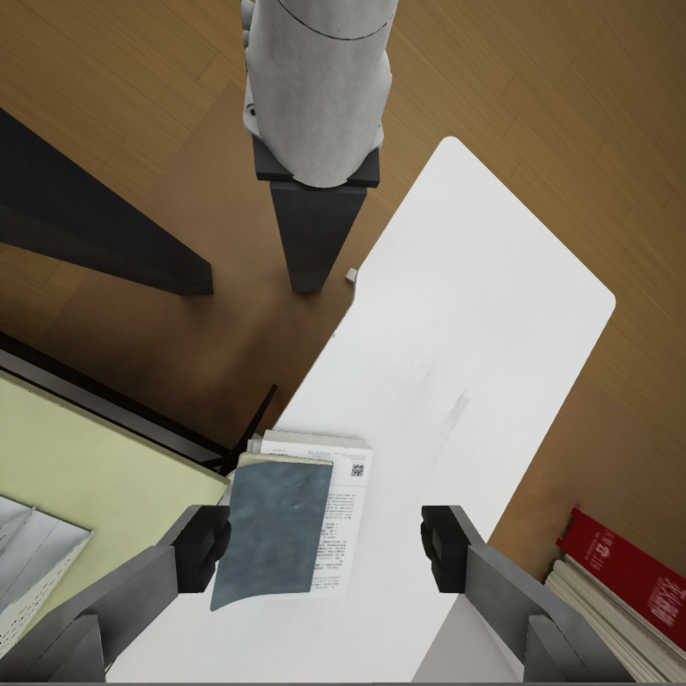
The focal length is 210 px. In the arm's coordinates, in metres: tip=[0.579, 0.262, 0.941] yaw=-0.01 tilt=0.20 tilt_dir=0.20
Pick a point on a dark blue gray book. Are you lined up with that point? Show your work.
Dark blue gray book: at (295, 514)
Spot straight below the gripper: (303, 346)
Error right in the image ≈ -0.021 m
Error up in the image ≈ -0.210 m
Image right, in the arm's axes = (cos(yaw), sin(yaw)) = (cos(-0.01), sin(-0.01)) = (1.000, -0.010)
Image up, in the arm's axes = (-sin(yaw), cos(yaw)) = (0.010, 1.000)
Move = error right · image right + error up · image up = -0.021 · (1.000, -0.010) + (-0.210) · (0.010, 1.000) = (-0.023, -0.210) m
Target = tip + move = (0.579, 0.262) + (-0.023, -0.210) = (0.556, 0.052) m
Distance to move = √((-0.023)² + (-0.210)²) = 0.211 m
Lined up (within 0.02 m)? 0.211 ≥ 0.02, so no
